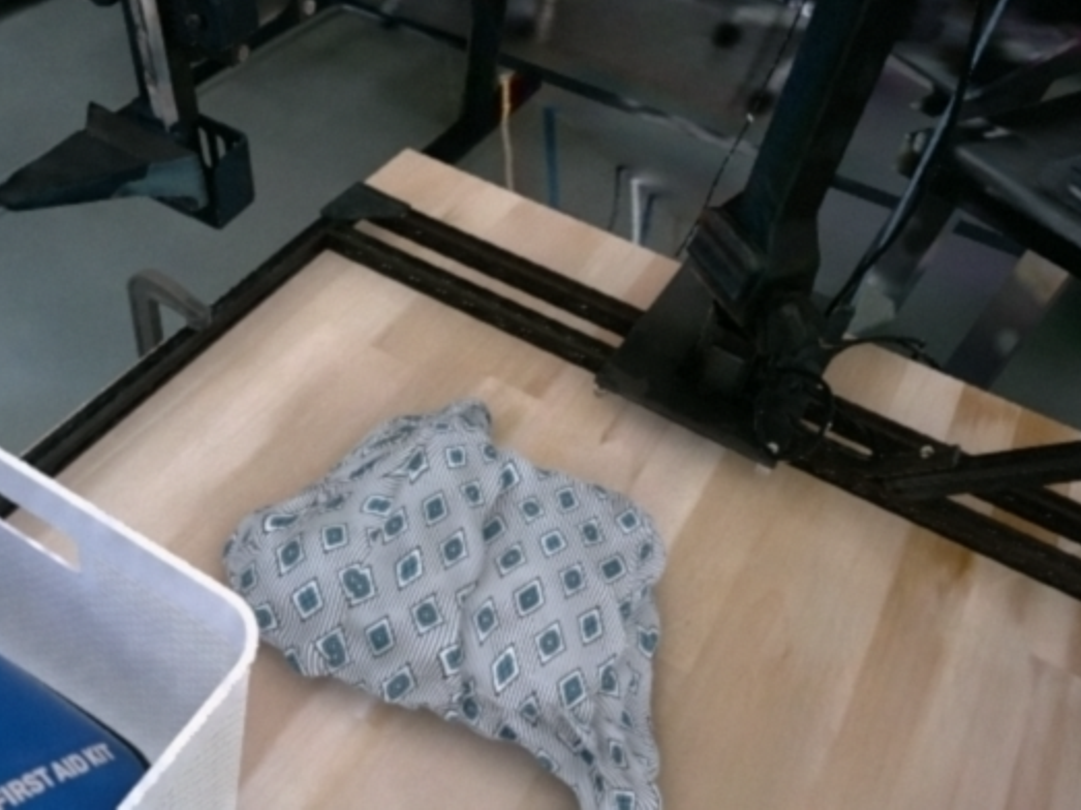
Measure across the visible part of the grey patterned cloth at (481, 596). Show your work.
Real size ~ 16.5 cm
Opposite edges: (428, 708), (542, 469)
Size in pixels = sqrt((542 - 428)**2 + (708 - 469)**2) = 265 px
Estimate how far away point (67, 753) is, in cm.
44.3
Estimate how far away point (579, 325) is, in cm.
86.0
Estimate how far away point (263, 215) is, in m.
2.294
